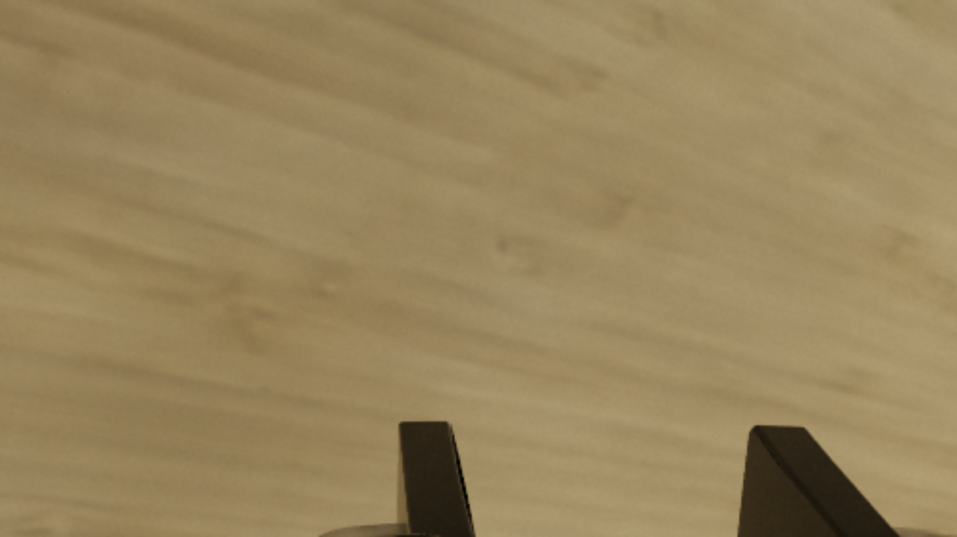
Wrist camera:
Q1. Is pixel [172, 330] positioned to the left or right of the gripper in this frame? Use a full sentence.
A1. To reach pixel [172, 330], the hand has to go left.

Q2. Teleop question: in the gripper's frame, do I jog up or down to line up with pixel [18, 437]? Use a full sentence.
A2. For pointing at pixel [18, 437], the required vertical shift in the gripper's frame is down.

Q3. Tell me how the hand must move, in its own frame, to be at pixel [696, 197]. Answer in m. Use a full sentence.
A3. The TCP reaches pixel [696, 197] after a tool-frame translation of 0.046 m right, 0.013 m up and 0.135 m forward.

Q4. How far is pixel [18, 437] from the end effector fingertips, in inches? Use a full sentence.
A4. The distance separating pixel [18, 437] from the fingertips is 4.7 in.

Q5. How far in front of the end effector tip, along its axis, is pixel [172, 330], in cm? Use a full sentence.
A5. Pixel [172, 330] lies ahead of the gripper tips, along the gripper axis, by 7.6 cm.

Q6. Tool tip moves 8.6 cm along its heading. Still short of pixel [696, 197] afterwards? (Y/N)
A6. Y

